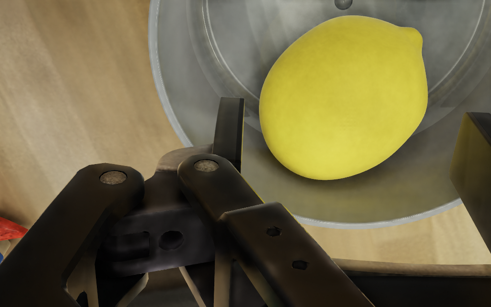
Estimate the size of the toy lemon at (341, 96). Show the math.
Physical span ≈ 5.6 cm
Edges: (259, 105), (427, 88)
Apparent span = sqrt((427 - 259)^2 + (105 - 88)^2) = 169 px
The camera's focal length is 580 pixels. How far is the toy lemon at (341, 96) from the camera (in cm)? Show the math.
Distance from the camera = focal length * physical span / apparent span = 580 * 5.6 / 169 = 19.2 cm
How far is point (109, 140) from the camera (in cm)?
24.8
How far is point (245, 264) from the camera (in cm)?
9.2
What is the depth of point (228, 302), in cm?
10.3
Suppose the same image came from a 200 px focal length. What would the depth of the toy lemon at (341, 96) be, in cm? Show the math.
Distance from the camera = focal length * physical span / apparent span = 200 * 5.6 / 169 = 6.6 cm
